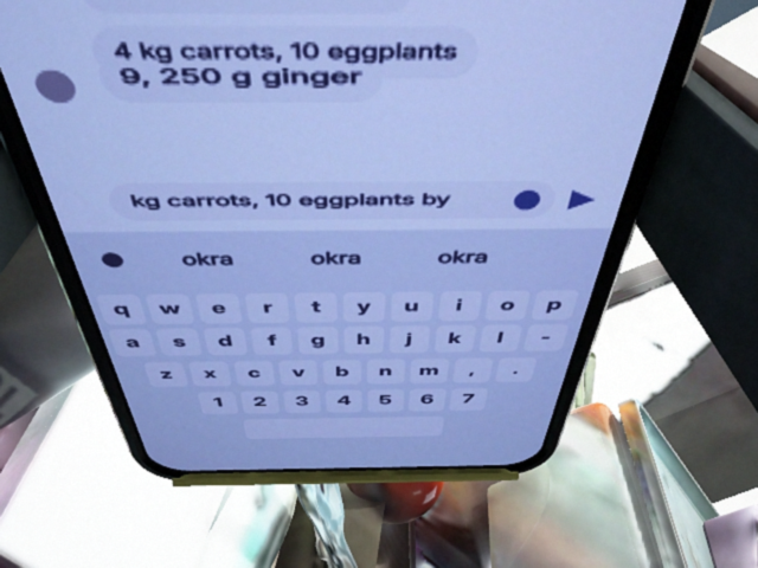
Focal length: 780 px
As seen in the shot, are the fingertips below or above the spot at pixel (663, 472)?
above
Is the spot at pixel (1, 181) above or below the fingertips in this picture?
below
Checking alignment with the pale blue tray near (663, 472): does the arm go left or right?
right
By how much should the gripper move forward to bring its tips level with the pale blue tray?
22.1 cm
